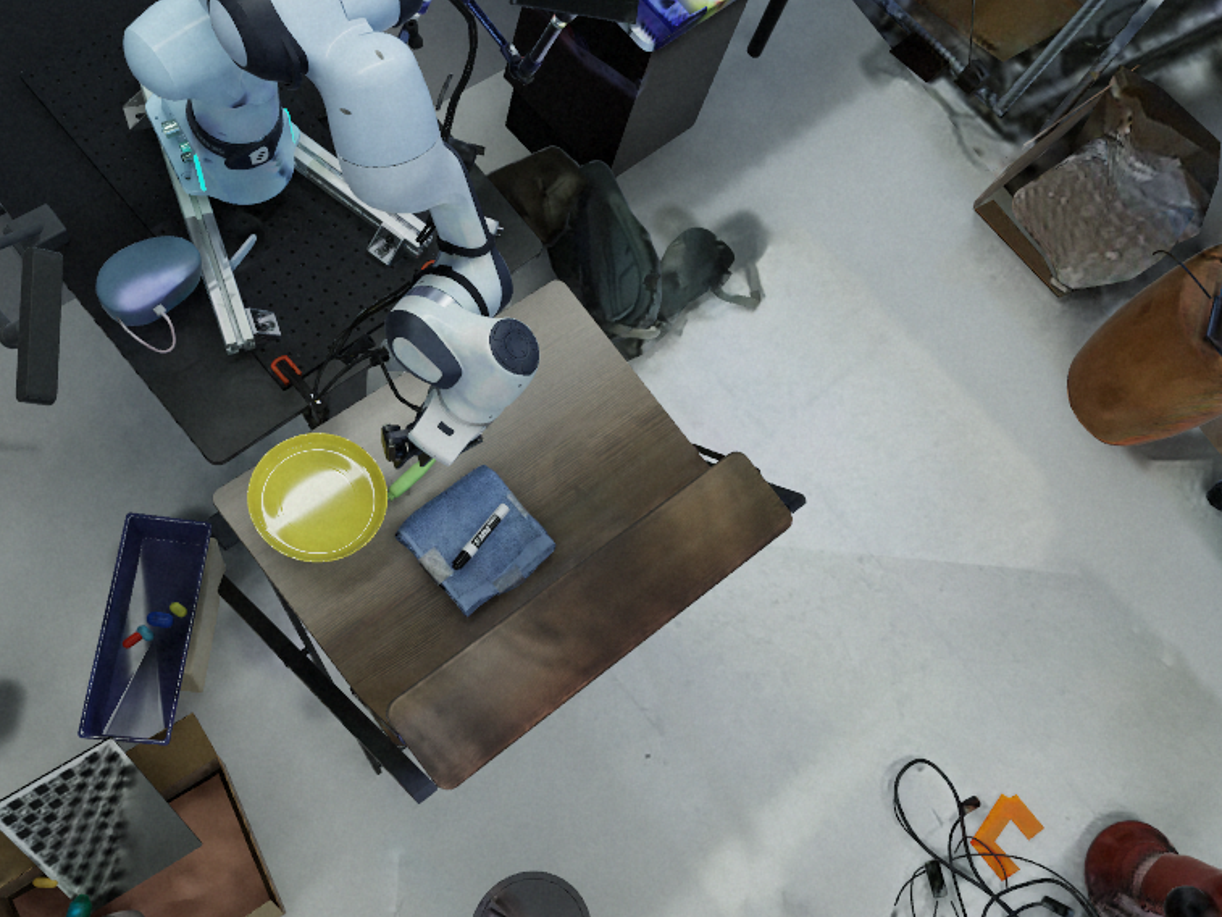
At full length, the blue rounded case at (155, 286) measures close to 0.15 meters.
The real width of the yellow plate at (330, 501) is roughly 0.18 meters.
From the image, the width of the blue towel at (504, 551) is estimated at 0.17 meters.
